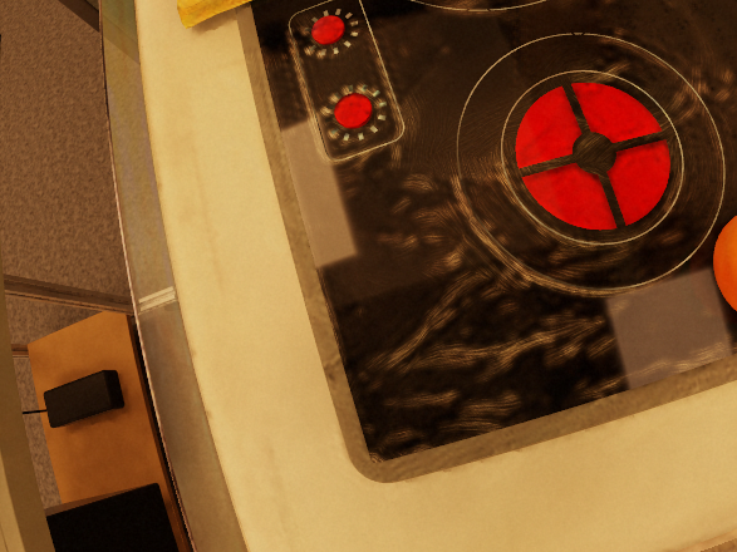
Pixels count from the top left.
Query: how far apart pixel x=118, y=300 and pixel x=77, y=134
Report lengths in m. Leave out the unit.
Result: 0.437
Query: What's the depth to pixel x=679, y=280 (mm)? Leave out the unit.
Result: 162
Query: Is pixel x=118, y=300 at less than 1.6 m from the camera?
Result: yes
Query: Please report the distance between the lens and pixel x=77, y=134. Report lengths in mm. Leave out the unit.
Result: 1025
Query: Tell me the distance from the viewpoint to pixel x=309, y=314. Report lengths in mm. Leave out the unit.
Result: 187
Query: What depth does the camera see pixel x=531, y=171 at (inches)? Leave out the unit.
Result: 7.0
